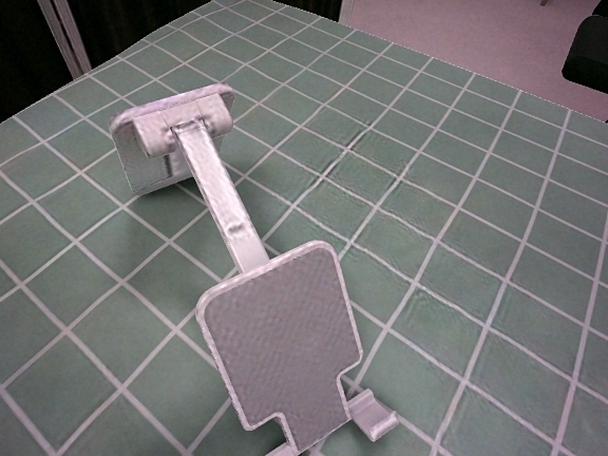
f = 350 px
1. Estimate the distance between the camera and the phone stand at (303, 335). Use cm. Answer in JSON.
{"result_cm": 15.7}
2. How far away does the spot at pixel (135, 137) sit from the point where this was shot (cm)? Answer in JSON.
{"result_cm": 16.9}
3. How far is it from the spot at pixel (135, 21) over to the phone stand at (303, 335) (cm)? Answer in JSON.
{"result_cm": 61.5}
4. What is the distance between the spot at pixel (98, 26) and the spot at pixel (207, 89), measured point to point (cm)? Answer in JSON.
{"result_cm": 50.1}
